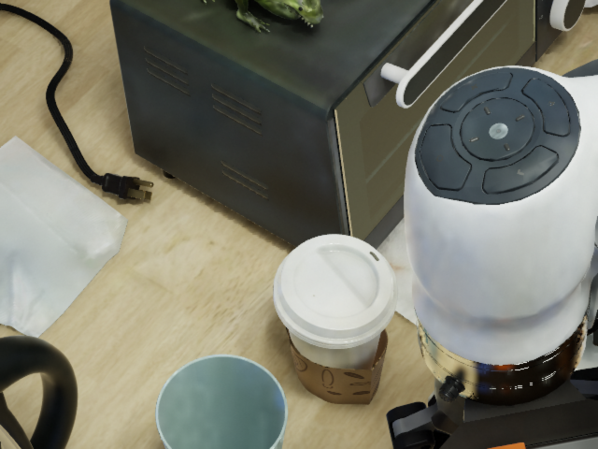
distance from the black power cord plug at (x=131, y=182) to the brown coffee sleeve at (x=367, y=382) (cm)?
28.6 cm.

Camera distance of the black power cord plug at (x=131, y=182) (cm)?
118.5 cm.

Work out how far the brown coffee sleeve at (x=367, y=382) is from the camera's viewpoint. Use cm.
104.0 cm.

Depth reading at the white lid at (x=364, y=284) (cm)?
100.2 cm.

What's the camera depth reading for the spot at pixel (x=339, y=168) (cm)?
103.0 cm.

Compute the depth of the spot at pixel (x=90, y=240) in camera coordinates. Use cm.
117.2 cm.

Please identify which of the spot at pixel (x=241, y=5) and the spot at pixel (x=580, y=413) is nearest the camera.
The spot at pixel (x=580, y=413).

